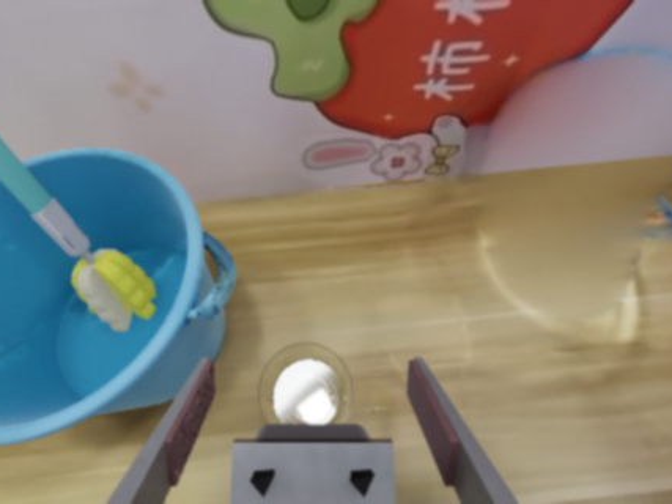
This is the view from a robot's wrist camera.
Which has the larger distance to the camera, the point at (x=166, y=380) or the clear glass tumbler at (x=321, y=388)? Format: JSON

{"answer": "clear glass tumbler at (x=321, y=388)"}

Which has the larger distance to the camera, the sponge brush at (x=120, y=282) or the point at (x=279, y=465)? Format: JSON

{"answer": "sponge brush at (x=120, y=282)"}

Which has the larger distance to the camera, the point at (x=96, y=233) or the point at (x=302, y=444)? Format: JSON

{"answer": "point at (x=96, y=233)"}

Which has the larger distance to the camera, the point at (x=49, y=214) or the point at (x=309, y=441)? Format: JSON

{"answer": "point at (x=49, y=214)"}

I need the actual distance from the sponge brush at (x=120, y=282) to the point at (x=309, y=441), not the on-screen one. Report lengths in mm. Format: JSON

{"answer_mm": 312}

